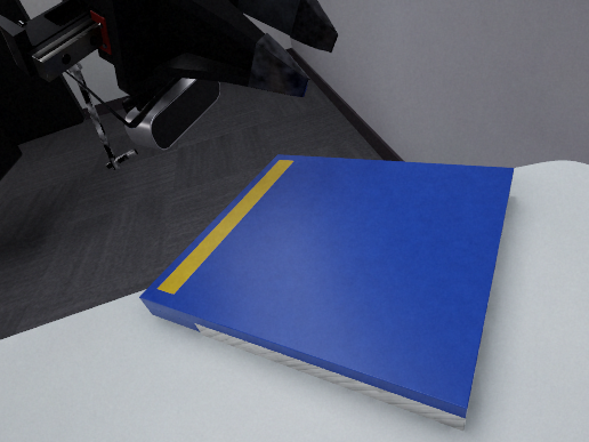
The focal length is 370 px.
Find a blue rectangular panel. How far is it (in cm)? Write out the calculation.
Location: (338, 248)
Opposite edges: (192, 242), (489, 299)
Size in the image = √((489 - 192)² + (299 - 242)²) = 302 px
Actual size ≈ 12.4 cm
Depth = focal length × actual size / size in the image = 370 × 12.4 / 302 = 15.2 cm
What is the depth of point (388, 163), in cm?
18.8
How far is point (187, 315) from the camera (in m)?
0.140
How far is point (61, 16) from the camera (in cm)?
14.9
